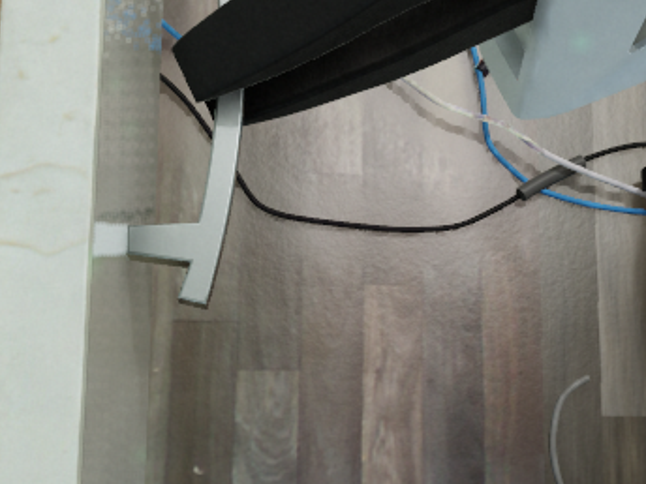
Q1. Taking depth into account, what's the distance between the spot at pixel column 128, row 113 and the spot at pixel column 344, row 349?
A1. 79.9 centimetres

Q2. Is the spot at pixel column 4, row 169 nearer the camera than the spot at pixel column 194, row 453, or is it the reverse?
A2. the spot at pixel column 4, row 169

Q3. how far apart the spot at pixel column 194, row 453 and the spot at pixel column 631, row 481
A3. 47.3 centimetres

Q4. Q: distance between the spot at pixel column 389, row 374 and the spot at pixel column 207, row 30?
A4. 80.6 centimetres

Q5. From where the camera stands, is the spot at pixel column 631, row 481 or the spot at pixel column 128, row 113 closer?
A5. the spot at pixel column 128, row 113

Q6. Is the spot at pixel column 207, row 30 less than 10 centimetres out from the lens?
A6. nope

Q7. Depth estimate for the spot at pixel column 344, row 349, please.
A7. 102.3 centimetres

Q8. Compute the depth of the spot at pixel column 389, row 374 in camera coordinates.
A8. 102.0 centimetres

